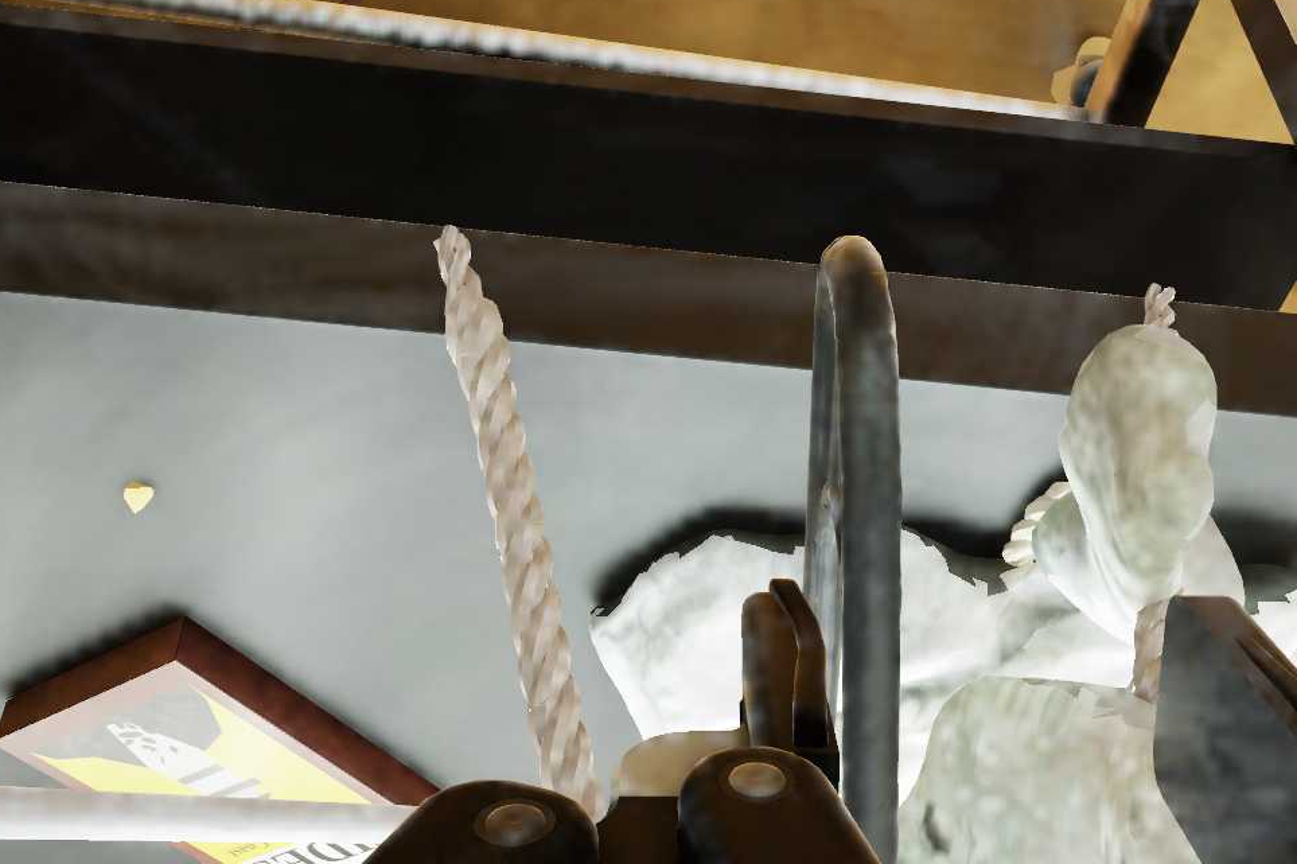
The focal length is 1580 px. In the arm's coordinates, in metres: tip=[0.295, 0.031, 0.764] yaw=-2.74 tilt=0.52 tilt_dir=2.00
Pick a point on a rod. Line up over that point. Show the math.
Rod: at (8, 816)
Going straight down, the gripper lands: above the picture
Gap right in the picture ≈ -0.119 m
Gap up in the picture ≈ -0.045 m
Picture right, in the arm's axes = (cos(yaw), sin(yaw)) = (cos(-2.74), sin(-2.74)) = (-0.920, -0.391)
Picture up, in the arm's axes = (-sin(yaw), cos(yaw)) = (0.391, -0.920)
Move = gap right × picture right + gap up × picture up = -0.119 × (-0.920, -0.391) + (-0.045) × (0.391, -0.920) = (0.092, 0.088) m
Target = tip + move = (0.295, 0.031) + (0.092, 0.088) = (0.387, 0.119) m
Length of the move = √(0.092² + 0.088²) = 0.127 m
Lined up to begin with (within 0.02 m)? 0.127 ≥ 0.02, so no
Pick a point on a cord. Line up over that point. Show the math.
Cord: at (520, 544)
Going straight down, the gripper lands: above the picture
Gap right in the picture ≈ -0.064 m
Gap up in the picture ≈ -0.129 m
Picture right, in the arm's axes = (cos(yaw), sin(yaw)) = (cos(-2.74), sin(-2.74)) = (-0.920, -0.391)
Picture up, in the arm's axes = (-sin(yaw), cos(yaw)) = (0.391, -0.920)
Move = gap right × picture right + gap up × picture up = -0.064 × (-0.920, -0.391) + (-0.129) × (0.391, -0.920) = (0.008, 0.144) m
Target = tip + move = (0.295, 0.031) + (0.008, 0.144) = (0.303, 0.175) m
Length of the move = √(0.008² + 0.144²) = 0.144 m
Lined up to begin with (within 0.02 m)? 0.144 ≥ 0.02, so no
